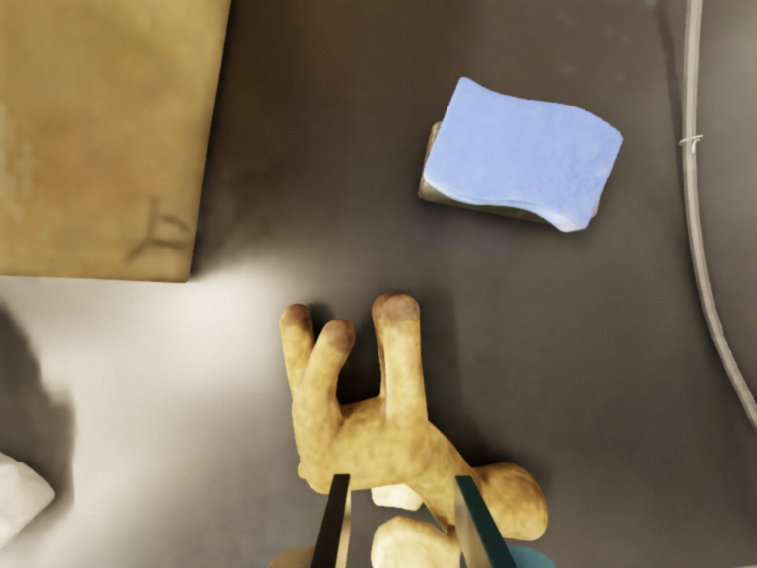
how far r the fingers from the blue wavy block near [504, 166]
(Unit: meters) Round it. roughly 0.18 m
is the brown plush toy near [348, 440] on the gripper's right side no
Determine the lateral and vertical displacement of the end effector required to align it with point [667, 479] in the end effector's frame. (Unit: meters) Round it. right by 0.22 m, then down by 0.07 m
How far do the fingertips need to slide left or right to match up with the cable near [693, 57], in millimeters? right by 206 mm
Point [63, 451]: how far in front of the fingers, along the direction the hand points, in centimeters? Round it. roughly 11 cm
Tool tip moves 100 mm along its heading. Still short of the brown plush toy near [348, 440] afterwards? no
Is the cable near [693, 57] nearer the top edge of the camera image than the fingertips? yes
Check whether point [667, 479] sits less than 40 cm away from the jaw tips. yes
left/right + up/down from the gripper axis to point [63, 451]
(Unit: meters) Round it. left by 0.27 m, then down by 0.05 m
